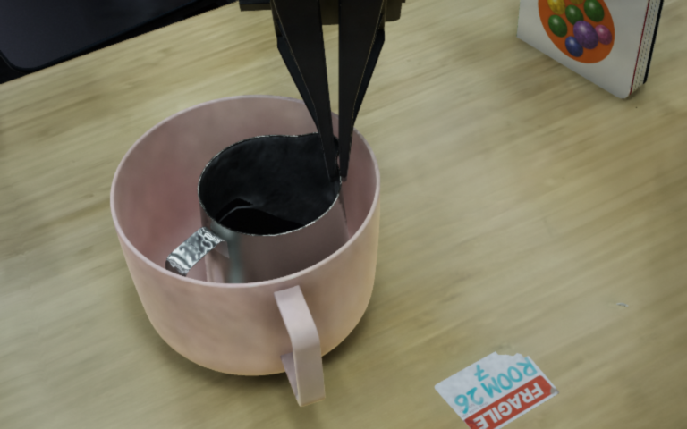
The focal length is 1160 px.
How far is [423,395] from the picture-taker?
0.56 meters

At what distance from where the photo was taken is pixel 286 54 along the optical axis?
1.845ft

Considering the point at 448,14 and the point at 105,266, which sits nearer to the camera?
the point at 105,266

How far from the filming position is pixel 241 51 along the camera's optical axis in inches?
29.40

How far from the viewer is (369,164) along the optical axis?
558 mm

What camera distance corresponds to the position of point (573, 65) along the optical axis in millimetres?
719

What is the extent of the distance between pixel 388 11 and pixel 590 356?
19.7 cm

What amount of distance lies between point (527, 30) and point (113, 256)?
0.976ft

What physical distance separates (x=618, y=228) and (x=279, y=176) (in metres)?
0.19

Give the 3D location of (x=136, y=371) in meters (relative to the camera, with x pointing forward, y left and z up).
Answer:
(0.579, 0.103, -0.078)

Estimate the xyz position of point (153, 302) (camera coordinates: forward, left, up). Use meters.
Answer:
(0.537, 0.088, -0.041)

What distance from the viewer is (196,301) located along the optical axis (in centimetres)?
51.2

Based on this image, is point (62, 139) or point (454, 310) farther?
point (62, 139)

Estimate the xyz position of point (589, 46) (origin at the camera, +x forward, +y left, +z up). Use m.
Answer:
(0.700, -0.148, 0.101)

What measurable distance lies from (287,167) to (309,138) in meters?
0.02

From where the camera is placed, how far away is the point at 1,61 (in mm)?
1934

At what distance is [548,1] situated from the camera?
2.316 feet

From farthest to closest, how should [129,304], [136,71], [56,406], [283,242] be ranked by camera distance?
[136,71] > [129,304] > [56,406] > [283,242]

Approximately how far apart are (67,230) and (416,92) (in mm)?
226

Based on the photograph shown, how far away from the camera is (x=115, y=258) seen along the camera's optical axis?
24.80 inches

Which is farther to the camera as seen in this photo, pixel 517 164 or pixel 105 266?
pixel 517 164

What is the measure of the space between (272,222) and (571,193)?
171 millimetres

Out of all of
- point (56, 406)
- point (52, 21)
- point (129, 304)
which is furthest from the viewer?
point (52, 21)
